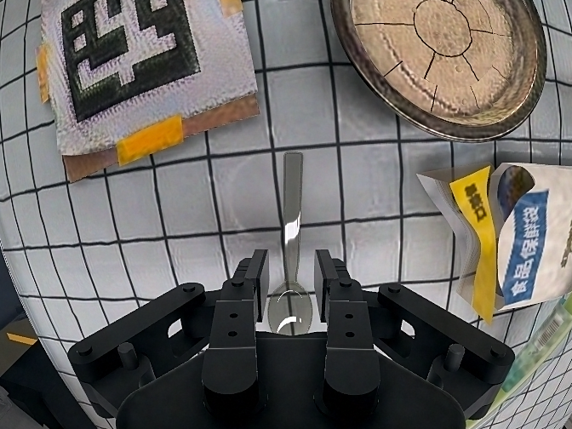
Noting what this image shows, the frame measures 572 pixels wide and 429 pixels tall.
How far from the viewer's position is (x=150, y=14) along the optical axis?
0.477 feet

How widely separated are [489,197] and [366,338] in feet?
0.530

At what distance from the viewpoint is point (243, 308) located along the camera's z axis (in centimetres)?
8.8

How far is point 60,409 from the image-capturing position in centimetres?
27.0

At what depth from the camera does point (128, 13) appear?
14.5 centimetres

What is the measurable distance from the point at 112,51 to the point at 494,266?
264 millimetres

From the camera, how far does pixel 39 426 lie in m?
0.230

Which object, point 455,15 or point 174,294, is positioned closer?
point 174,294

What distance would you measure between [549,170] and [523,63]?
6.6 cm

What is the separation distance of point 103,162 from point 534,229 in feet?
0.901

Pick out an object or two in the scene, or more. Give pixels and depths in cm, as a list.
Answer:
- clear grey spoon (284, 306): 19.6 cm
- fiducial marker board (115, 105): 16.0 cm

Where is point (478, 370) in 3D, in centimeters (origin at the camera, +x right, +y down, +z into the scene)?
(5.4, 4.4, 6.5)

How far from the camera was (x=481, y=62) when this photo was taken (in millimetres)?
130

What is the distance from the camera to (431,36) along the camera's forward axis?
0.424 feet

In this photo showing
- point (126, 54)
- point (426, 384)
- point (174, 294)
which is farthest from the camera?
point (126, 54)

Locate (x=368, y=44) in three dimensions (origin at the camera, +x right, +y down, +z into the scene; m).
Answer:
(0.041, -0.087, 0.133)

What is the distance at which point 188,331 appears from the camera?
0.107 m

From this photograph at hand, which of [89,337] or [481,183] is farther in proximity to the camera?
[481,183]
